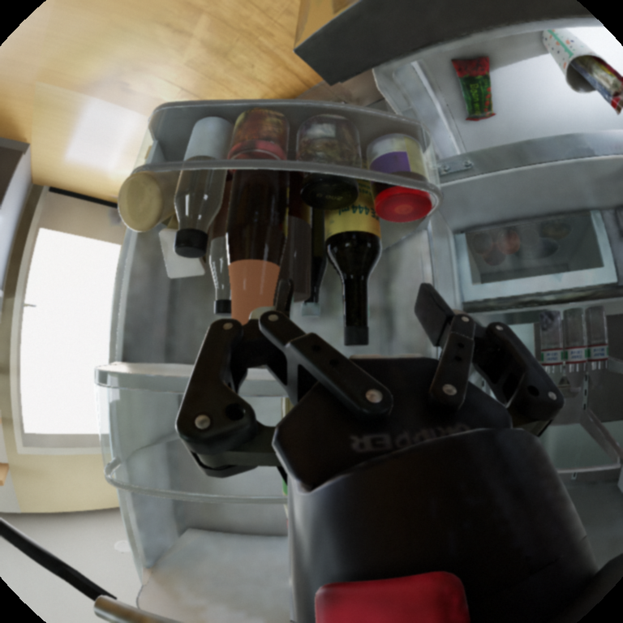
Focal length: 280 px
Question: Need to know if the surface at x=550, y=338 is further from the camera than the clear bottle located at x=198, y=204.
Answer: yes

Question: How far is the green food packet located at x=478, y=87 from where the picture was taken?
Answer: roughly 33.5 cm

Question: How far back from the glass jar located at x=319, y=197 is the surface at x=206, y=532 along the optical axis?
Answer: roughly 5.9 cm

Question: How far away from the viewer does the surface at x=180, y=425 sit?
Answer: roughly 7.0 cm

